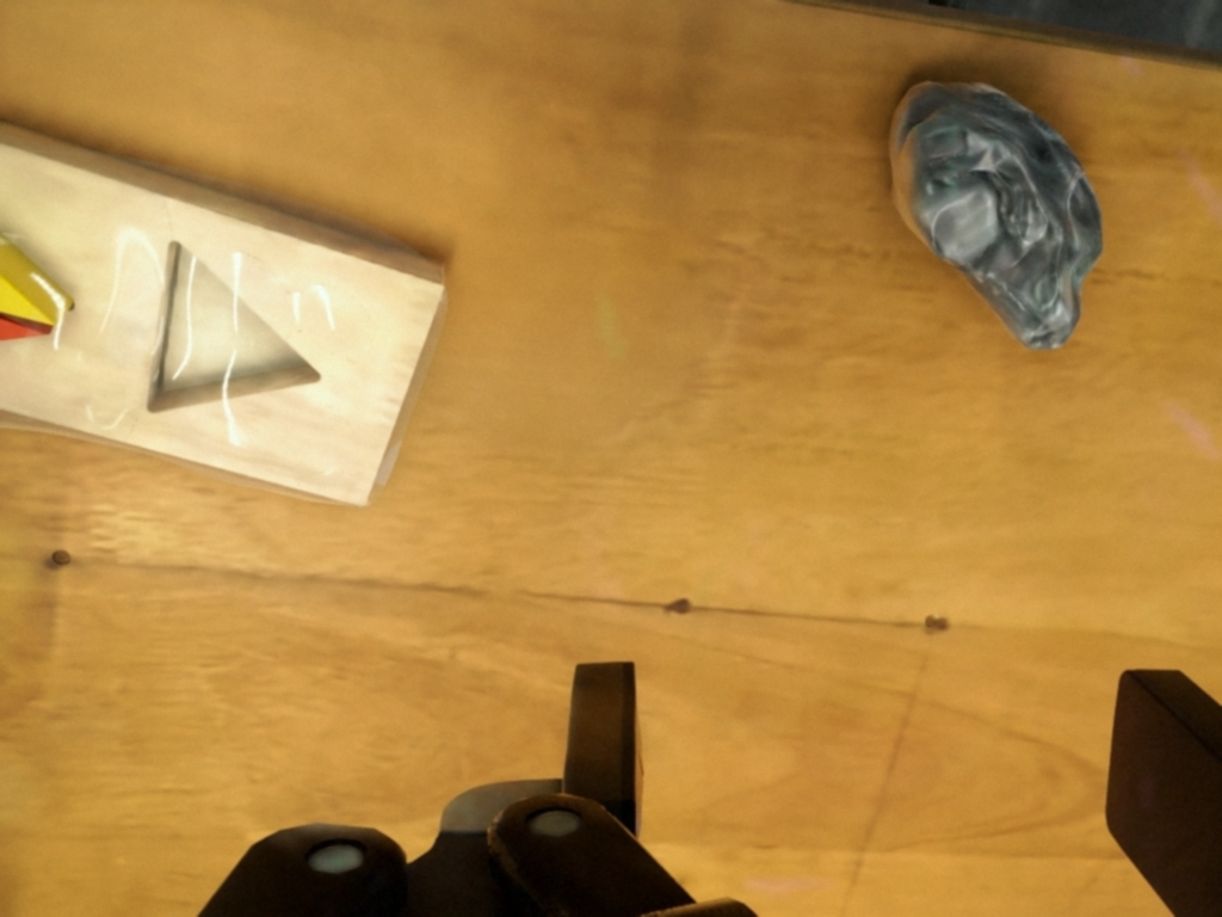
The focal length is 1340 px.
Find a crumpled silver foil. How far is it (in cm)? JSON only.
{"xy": [987, 223], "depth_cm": 25.7}
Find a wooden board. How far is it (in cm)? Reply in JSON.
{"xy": [201, 346], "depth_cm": 26.4}
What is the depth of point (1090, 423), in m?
0.320
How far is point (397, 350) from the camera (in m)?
0.271
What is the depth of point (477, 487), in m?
0.305
